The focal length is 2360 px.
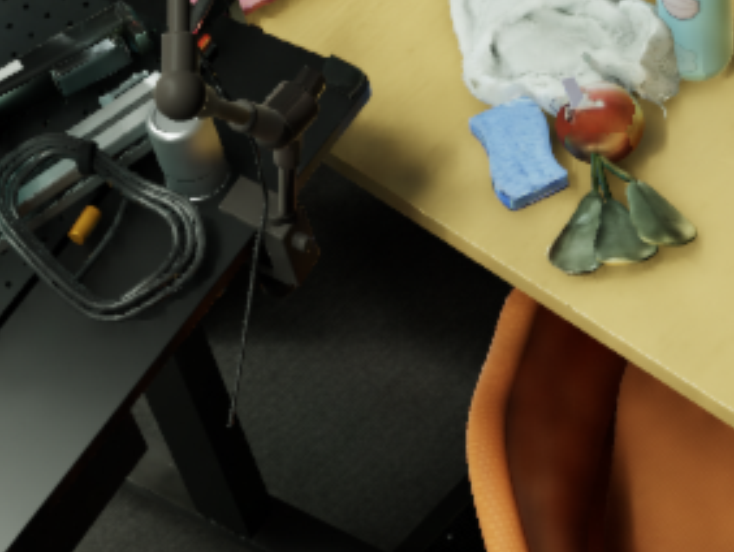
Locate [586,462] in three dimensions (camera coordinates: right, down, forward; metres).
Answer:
(0.220, 0.186, 2.363)

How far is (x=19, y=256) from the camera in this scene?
6.538 ft

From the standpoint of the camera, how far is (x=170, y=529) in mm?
2902

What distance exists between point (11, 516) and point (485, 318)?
1232 mm

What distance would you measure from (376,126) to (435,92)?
2.66 inches

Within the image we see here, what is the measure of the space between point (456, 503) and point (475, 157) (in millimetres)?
755

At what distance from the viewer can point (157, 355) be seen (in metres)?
1.926

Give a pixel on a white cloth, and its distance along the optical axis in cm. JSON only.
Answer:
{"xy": [527, 32], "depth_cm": 220.9}

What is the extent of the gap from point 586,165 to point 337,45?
0.969 ft

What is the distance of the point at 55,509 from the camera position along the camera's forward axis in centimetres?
196.3

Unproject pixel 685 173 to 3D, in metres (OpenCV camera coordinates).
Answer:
(0.292, -0.094, 2.160)

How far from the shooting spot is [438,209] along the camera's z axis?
2180mm

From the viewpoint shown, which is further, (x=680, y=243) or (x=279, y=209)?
(x=680, y=243)

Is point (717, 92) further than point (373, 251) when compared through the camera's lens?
No

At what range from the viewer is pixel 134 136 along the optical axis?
6.583 feet

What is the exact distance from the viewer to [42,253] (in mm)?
1943

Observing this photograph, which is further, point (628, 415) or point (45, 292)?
point (628, 415)

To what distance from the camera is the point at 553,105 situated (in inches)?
86.28
